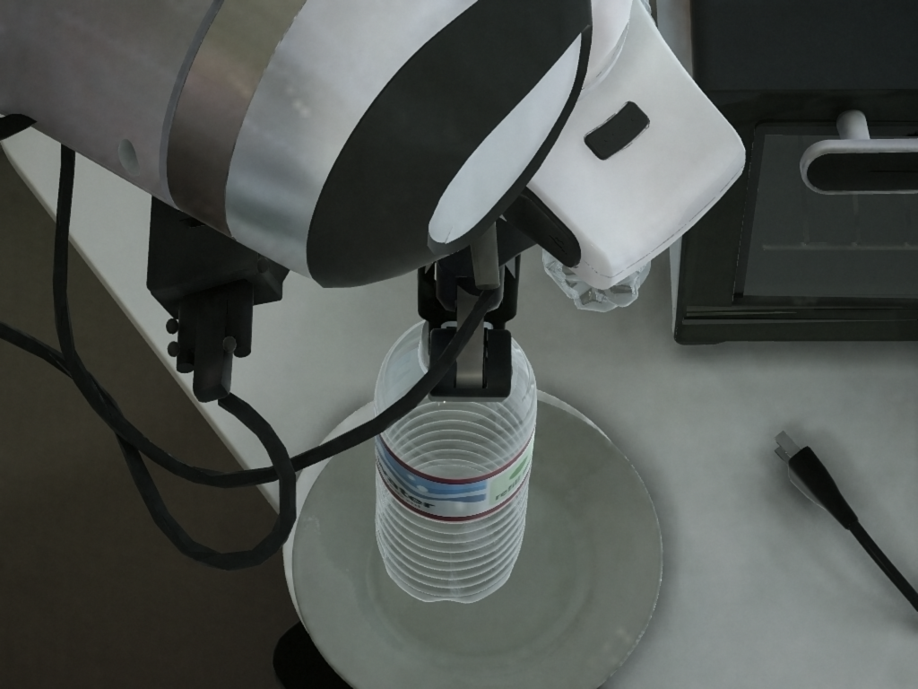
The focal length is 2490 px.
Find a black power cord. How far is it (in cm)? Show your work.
Pixel: (827, 492)
Endpoints: (777, 435), (894, 585)
Apparent size = √((894 − 777)² + (585 − 435)²) = 190 px
True size ≈ 9.2 cm
Depth = focal length × true size ÷ apparent size = 2490 × 9.2 ÷ 190 = 120.6 cm
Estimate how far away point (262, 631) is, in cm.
195.0
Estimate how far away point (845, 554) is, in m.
1.170
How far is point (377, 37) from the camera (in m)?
0.610
